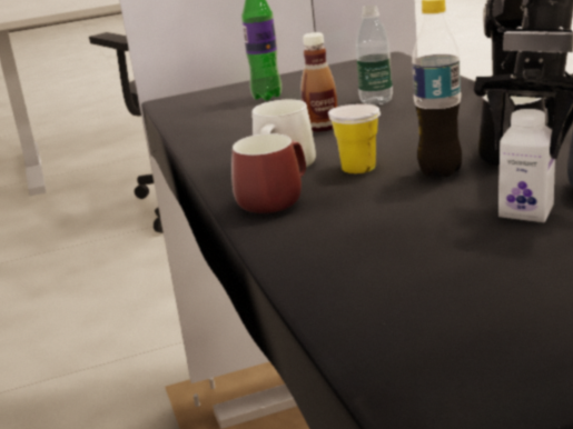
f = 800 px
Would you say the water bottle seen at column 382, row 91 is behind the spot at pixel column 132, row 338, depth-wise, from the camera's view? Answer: No.
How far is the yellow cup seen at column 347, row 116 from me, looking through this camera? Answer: Approx. 1.18 m.
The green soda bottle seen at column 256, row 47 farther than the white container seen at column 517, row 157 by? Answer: Approx. 0.57 m.
